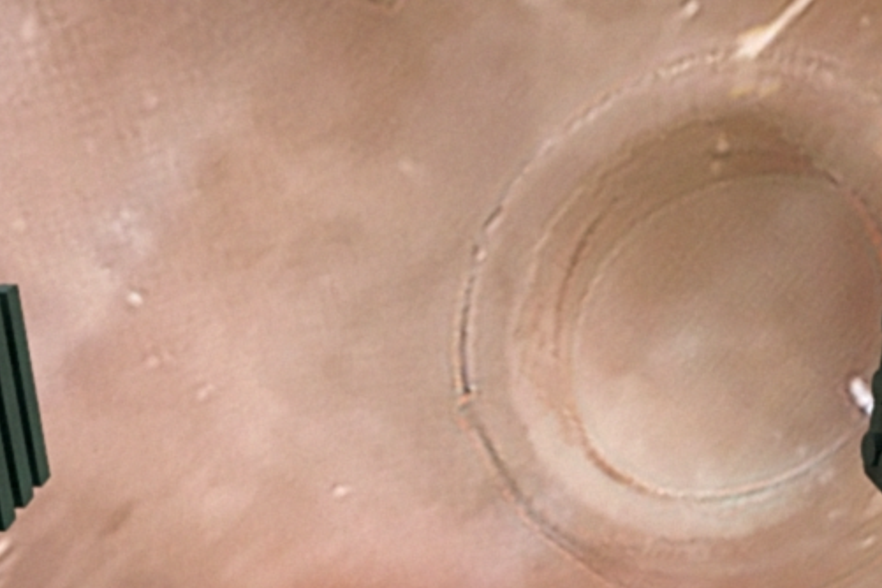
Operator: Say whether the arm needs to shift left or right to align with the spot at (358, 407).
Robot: left
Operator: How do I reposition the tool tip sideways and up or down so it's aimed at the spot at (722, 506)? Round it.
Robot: right 0.06 metres, down 0.06 metres
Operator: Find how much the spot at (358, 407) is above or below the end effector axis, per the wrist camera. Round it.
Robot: down 0.04 metres
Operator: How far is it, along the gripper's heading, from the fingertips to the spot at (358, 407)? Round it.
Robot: approx. 0.07 metres
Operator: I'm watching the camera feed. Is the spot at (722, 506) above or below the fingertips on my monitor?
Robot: below
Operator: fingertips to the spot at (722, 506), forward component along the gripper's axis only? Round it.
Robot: approx. 0.08 metres
